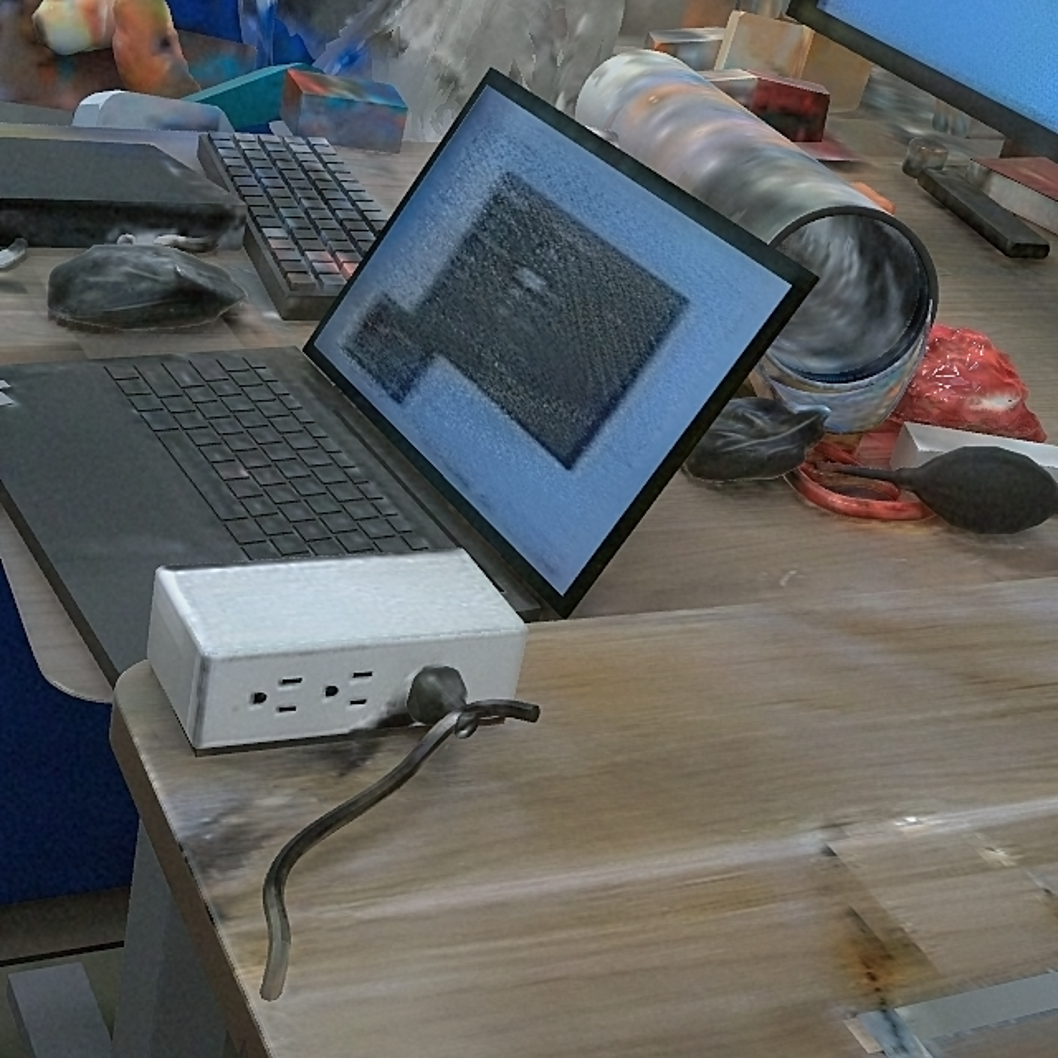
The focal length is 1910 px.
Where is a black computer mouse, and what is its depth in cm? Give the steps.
Location: (149, 288)
Edges: (48, 287), (243, 287)
Span in pixels = 243 - 48 = 195 px
True span ≈ 12.1 cm
Distance = focal length × true span / span in pixels = 1910 × 12.1 / 195 = 118.5 cm
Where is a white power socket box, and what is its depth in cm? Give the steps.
Location: (235, 622)
Edges: (150, 663), (525, 640)
Span in pixels = √((525 - 150)² + (663 - 640)²) = 376 px
True span ≈ 15.1 cm
Distance = focal length × true span / span in pixels = 1910 × 15.1 / 376 = 76.7 cm
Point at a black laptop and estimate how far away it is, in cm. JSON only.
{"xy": [495, 343], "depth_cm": 104.5}
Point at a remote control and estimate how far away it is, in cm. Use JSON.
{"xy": [979, 215], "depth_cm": 170.3}
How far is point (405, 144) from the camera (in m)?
1.61
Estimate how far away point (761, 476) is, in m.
1.13
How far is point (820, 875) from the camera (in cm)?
75.4
